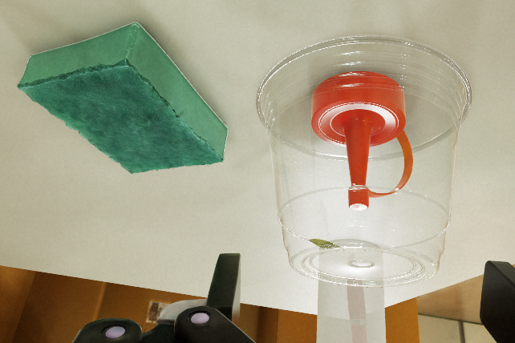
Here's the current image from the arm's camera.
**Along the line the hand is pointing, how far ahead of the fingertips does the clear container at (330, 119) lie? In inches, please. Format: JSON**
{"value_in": 0.7}

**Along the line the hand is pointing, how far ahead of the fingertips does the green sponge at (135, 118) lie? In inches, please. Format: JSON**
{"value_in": 1.9}

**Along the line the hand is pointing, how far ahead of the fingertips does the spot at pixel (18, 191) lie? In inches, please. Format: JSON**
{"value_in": 7.2}

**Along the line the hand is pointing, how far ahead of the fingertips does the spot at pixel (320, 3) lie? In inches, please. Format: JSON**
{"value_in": 0.7}

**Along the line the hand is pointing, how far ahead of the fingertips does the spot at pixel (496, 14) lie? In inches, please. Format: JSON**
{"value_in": 0.6}

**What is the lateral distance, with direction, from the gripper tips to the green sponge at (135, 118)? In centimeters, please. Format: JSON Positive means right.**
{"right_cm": -9.0}

